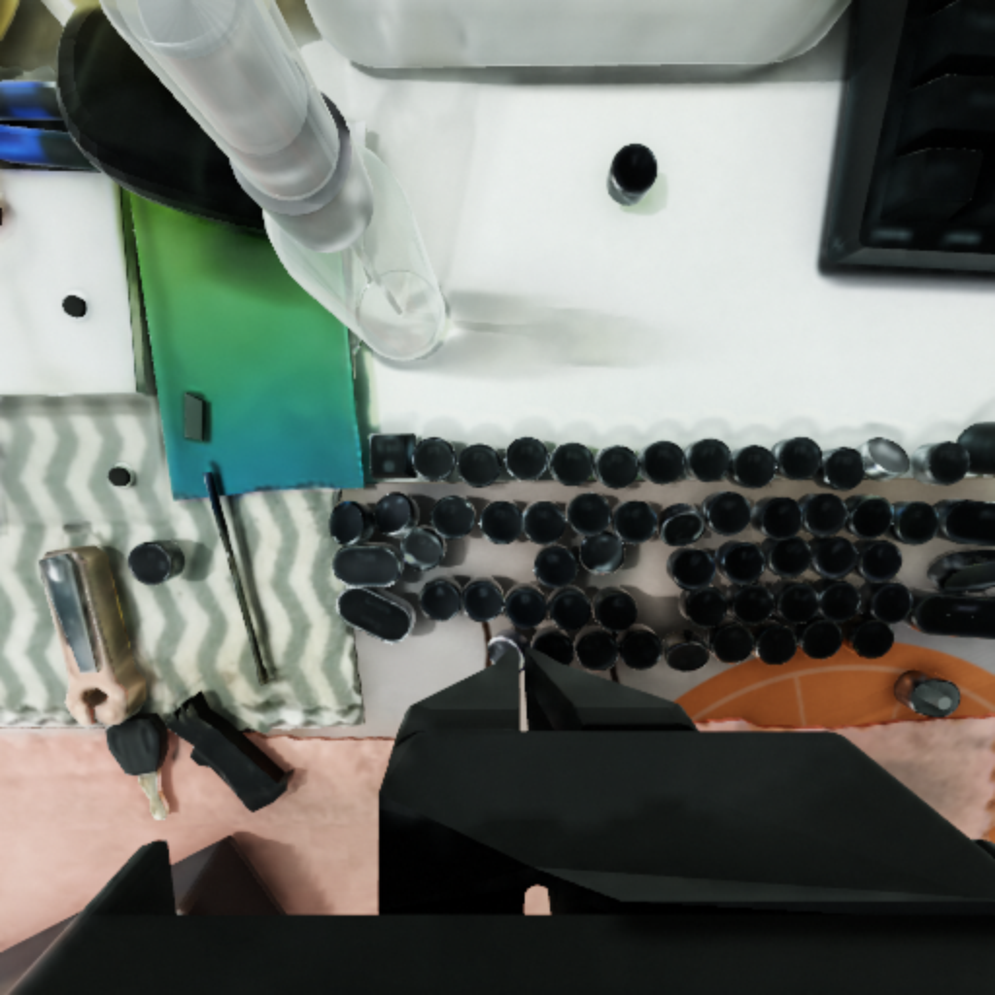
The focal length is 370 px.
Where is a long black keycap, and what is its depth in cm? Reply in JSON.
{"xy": [939, 618], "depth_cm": 14.5}
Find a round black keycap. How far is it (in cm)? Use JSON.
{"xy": [350, 521], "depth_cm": 13.7}
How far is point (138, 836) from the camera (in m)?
0.162
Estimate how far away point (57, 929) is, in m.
0.156
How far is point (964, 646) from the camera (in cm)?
15.6
